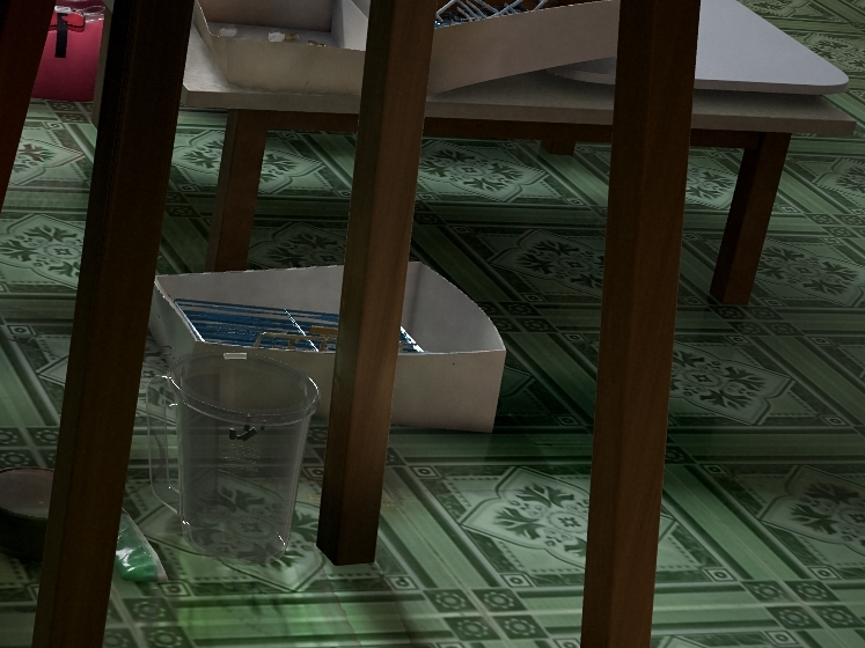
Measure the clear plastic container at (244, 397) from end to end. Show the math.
Actual size ≈ 18.5 cm
Opposite edges: (198, 552), (243, 350)
Size in pixels = √((243 - 198)² + (552 - 350)²) = 207 px
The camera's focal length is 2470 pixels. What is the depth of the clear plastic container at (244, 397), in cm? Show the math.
Depth = focal length × actual size / size in pixels = 2470 × 18.5 / 207 = 220.7 cm
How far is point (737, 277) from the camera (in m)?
2.922
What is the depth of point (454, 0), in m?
2.737
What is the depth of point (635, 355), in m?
1.604
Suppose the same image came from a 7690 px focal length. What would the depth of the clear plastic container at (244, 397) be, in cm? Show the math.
Depth = focal length × actual size / size in pixels = 7690 × 18.5 / 207 = 687.3 cm
